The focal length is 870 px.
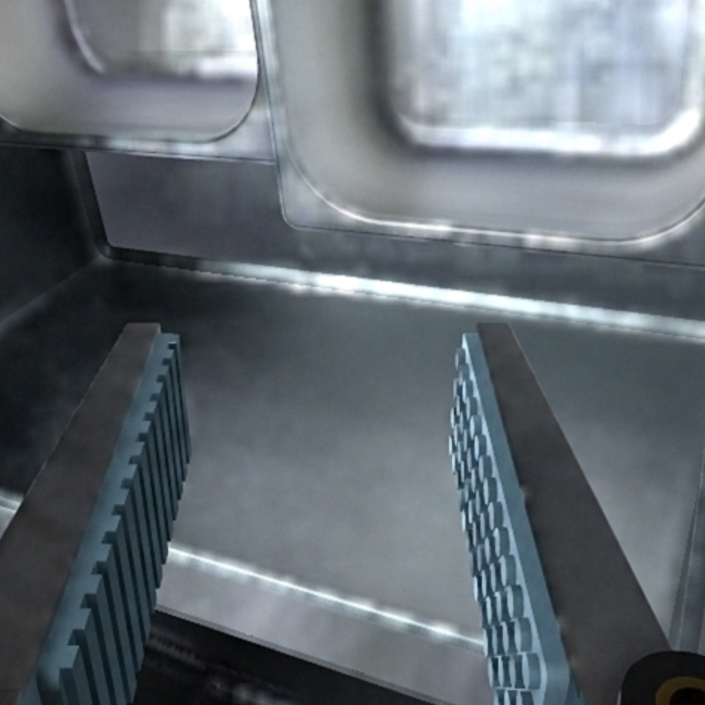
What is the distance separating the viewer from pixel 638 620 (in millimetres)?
80

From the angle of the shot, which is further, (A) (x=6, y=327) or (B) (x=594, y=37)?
(A) (x=6, y=327)

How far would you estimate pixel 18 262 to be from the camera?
26.81 inches

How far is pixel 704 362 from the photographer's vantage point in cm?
54.1

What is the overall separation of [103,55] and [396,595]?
46.5cm

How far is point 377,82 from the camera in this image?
56.2cm

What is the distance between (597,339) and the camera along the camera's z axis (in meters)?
0.57

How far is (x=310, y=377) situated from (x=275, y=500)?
119 mm

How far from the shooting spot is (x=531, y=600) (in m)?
0.08

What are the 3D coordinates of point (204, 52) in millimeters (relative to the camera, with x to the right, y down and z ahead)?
(-105, -212, 612)

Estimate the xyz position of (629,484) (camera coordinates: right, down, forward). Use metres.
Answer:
(0.143, 0.068, 0.454)

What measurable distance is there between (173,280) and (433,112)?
10.57 inches

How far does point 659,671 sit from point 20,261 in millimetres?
683

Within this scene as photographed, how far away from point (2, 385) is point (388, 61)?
338 millimetres

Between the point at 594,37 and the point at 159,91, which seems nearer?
the point at 594,37

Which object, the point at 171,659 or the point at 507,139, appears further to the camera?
the point at 171,659

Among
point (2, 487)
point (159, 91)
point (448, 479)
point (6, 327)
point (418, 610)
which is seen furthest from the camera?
point (6, 327)

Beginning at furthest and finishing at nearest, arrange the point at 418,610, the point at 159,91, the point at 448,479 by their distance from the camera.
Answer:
the point at 159,91
the point at 448,479
the point at 418,610

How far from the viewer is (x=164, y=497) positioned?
0.382ft

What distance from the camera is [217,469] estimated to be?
0.50 m

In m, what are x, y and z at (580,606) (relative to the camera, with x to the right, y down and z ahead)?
(0.021, 0.023, 0.082)

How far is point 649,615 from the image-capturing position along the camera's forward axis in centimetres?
8.1

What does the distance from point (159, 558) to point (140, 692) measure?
90.0 cm
